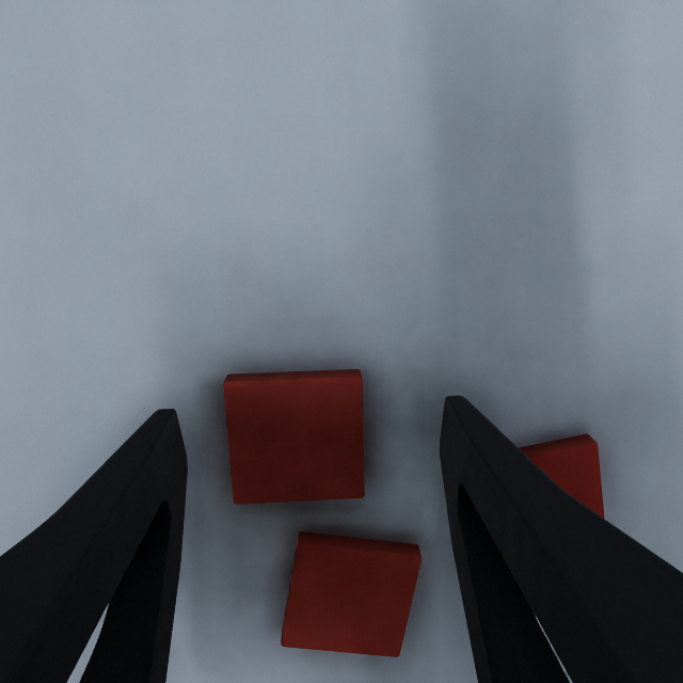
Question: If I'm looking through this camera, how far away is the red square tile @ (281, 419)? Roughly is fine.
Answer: 0.12 m, roughly.

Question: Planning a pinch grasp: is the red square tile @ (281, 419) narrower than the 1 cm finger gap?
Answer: No.

